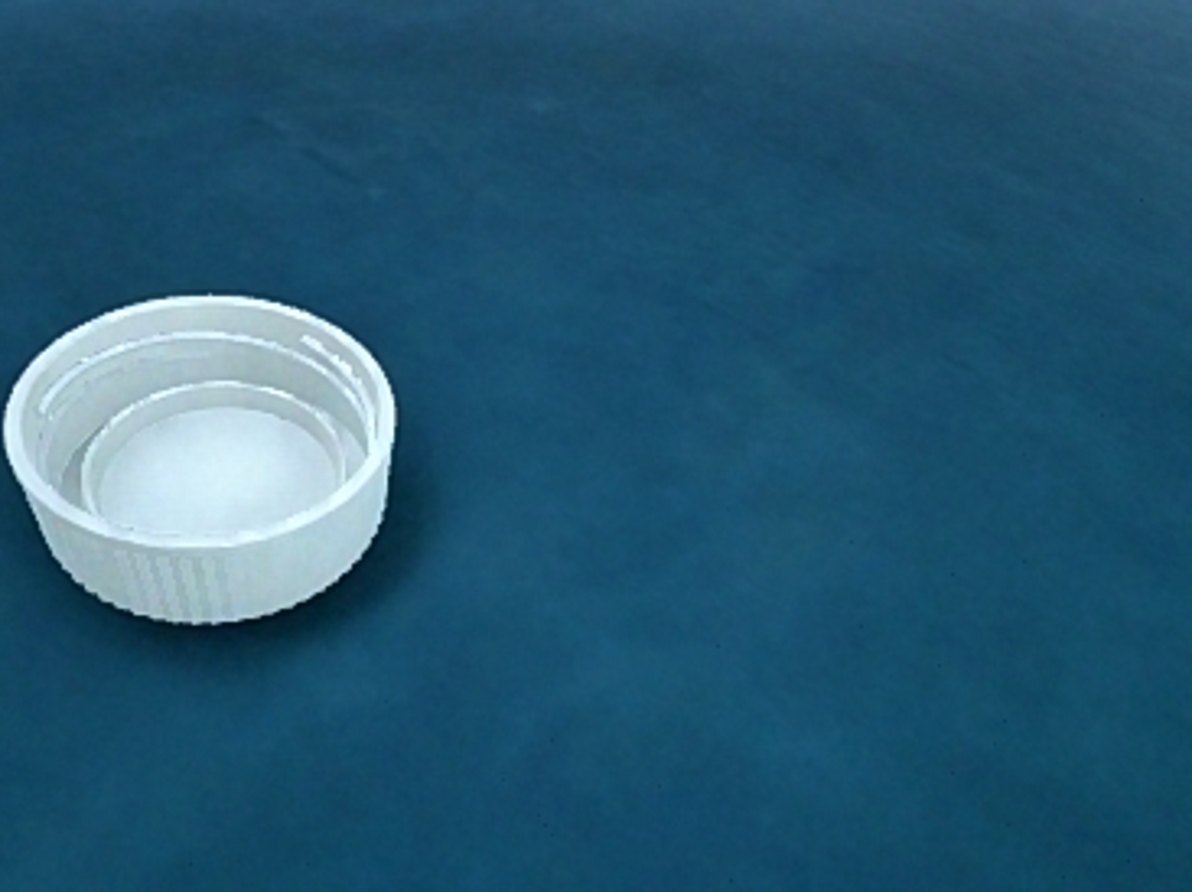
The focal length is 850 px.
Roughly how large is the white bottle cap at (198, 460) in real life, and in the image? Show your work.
True span ≈ 2.8 cm
Edge pixels: (9, 460), (390, 460)
Apparent span = 390 - 9 = 381 px
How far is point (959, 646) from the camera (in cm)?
8.0
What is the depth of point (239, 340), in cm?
8.0
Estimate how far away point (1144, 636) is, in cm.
8.4
